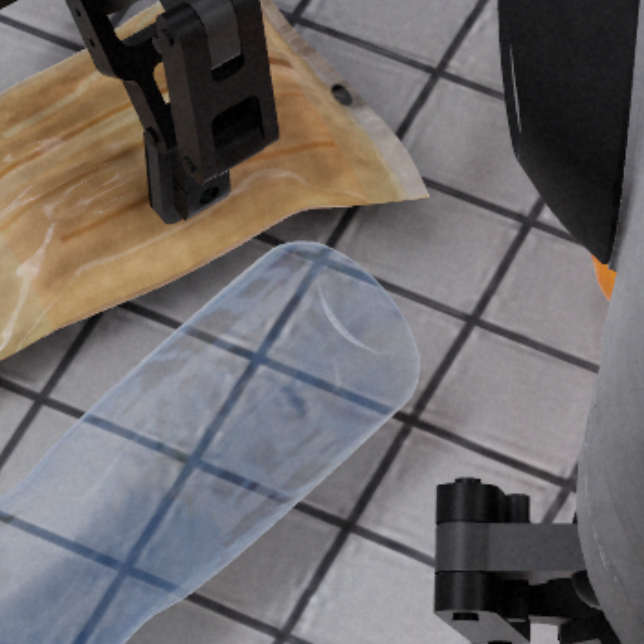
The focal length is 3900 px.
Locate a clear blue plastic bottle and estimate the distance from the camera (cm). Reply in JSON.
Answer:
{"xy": [171, 461], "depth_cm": 100.1}

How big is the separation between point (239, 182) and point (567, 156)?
536 millimetres

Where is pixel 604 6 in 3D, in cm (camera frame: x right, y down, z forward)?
(3.9, -4.4, 54.5)

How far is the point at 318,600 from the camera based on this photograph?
1040 mm

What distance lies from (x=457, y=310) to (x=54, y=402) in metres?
0.116

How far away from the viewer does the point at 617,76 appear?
1.785 ft

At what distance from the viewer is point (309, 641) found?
3.389 ft

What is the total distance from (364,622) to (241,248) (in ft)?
0.422

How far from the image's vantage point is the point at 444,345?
1.088m

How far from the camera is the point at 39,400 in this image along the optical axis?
107.9 centimetres

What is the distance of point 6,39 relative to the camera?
1155 millimetres

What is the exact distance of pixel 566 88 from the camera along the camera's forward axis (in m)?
0.551

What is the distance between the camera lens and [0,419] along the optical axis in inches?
42.35

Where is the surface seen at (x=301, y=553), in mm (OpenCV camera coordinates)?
(-5, 62, 1049)

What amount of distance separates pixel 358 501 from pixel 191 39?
15.1 cm
